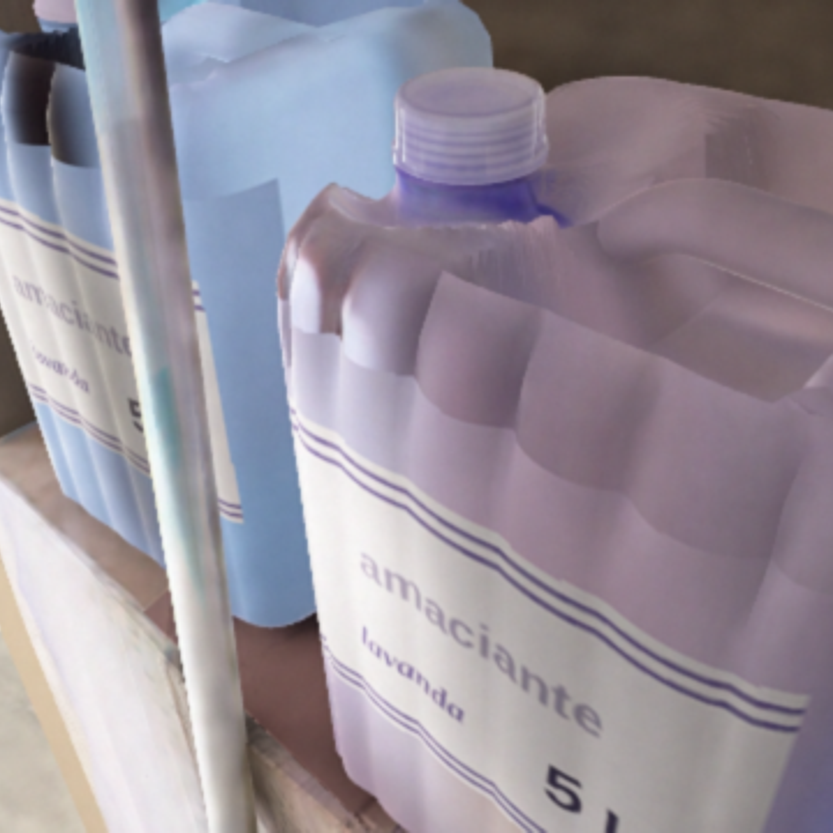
From this photo, how wide is the bottle cap @ column 510, row 144 (millimeters)?
45 mm

